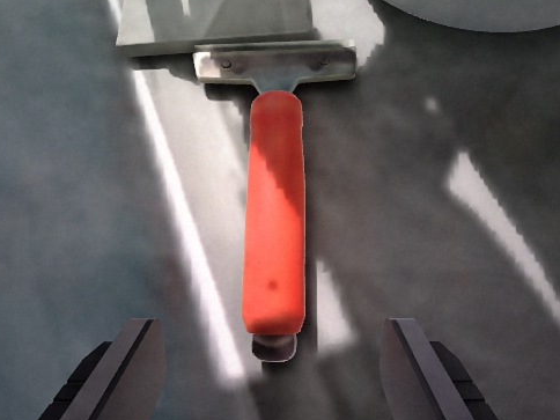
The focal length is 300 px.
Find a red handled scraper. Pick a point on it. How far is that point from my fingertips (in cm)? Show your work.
Where the fingertips would meet: at (272, 349), depth ~ 8.1 cm
Red handled scraper: at (258, 66), depth ~ 18.7 cm
Forward = object depth - fingertip depth = 18.7 - 8.1 = 10.6 cm
Right of the fingertips ~ -1.3 cm
Down from the fingertips ~ -11.4 cm
Distance = sqrt(forward**2 + right**2 + down**2) = sqrt(10.6**2 + (-1.3)**2 + (-11.4)**2) = 15.6 cm
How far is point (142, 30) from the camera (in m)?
0.202
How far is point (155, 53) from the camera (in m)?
0.206
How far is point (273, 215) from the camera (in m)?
0.142
